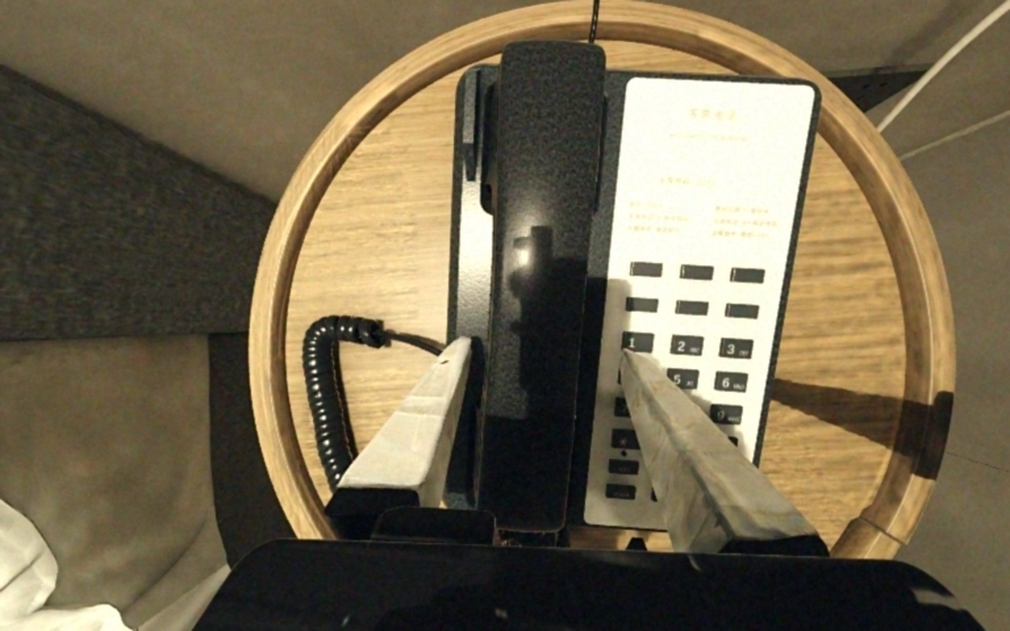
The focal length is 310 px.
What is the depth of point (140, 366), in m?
0.36
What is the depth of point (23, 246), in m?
0.27
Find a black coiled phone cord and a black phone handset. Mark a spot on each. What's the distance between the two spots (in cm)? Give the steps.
Black coiled phone cord: pixel (334, 458), depth ≈ 17.3 cm
Black phone handset: pixel (531, 418), depth ≈ 11.0 cm
Offset in the image plane ≈ 11.4 cm
Depth offset = 17.3 − 11.0 = 6.3 cm
Distance = √(offset in the image plane² + depth offset²) = √(11.4² + 6.3²) = 13.0 cm
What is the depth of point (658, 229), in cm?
13.3
